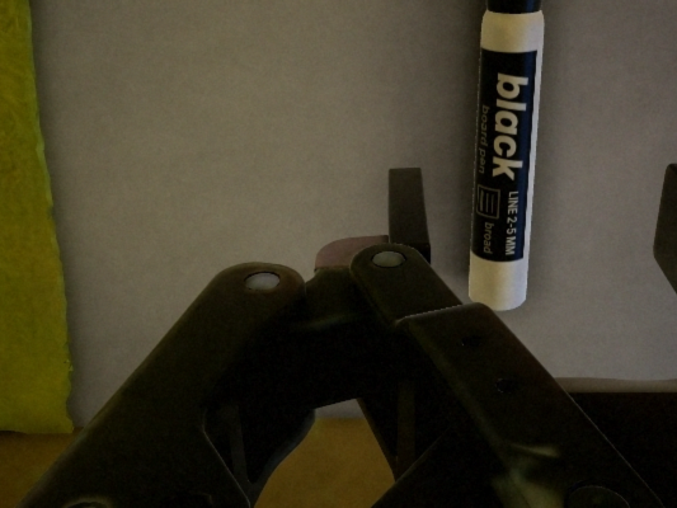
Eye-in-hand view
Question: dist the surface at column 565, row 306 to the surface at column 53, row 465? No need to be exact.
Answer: 9 inches.

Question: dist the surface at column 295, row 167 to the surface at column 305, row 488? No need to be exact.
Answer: 4 inches.

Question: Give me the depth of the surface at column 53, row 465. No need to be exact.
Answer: 3 inches.

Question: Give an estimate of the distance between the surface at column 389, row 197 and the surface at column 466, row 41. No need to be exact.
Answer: 4 inches.

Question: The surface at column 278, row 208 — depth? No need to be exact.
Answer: 10 inches.

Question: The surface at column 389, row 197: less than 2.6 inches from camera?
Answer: No.

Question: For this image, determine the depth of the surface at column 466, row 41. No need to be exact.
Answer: 9 inches.

